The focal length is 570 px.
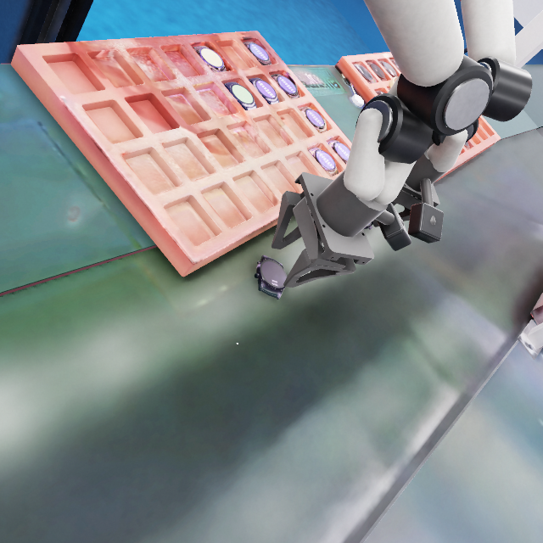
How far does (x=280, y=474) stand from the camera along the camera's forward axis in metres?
0.533

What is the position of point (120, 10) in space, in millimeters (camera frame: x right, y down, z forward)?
(-567, -977, 2126)

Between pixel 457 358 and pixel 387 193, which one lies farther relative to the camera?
pixel 457 358

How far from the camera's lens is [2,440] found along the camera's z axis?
0.411 metres

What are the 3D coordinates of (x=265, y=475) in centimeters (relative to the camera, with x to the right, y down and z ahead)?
(-0.6, 18.8, 52.3)

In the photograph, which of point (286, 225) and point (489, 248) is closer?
point (286, 225)

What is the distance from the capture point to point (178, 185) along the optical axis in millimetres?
629

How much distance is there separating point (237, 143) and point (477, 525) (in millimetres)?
534

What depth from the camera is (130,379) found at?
496 millimetres

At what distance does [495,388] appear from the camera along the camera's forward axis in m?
0.816

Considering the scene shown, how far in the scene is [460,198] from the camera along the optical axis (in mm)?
1130

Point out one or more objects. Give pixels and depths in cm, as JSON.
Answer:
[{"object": "dark round smartwatch", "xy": [274, 275], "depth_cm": 66.4}, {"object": "salmon-pink tray", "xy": [186, 163], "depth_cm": 66.5}]

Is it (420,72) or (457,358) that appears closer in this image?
(420,72)

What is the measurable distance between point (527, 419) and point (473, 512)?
0.753 ft

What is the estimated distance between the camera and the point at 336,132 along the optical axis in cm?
90.0

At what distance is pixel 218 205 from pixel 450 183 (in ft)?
2.144

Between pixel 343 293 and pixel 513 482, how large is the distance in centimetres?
32.2

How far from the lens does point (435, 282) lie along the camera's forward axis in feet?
2.934
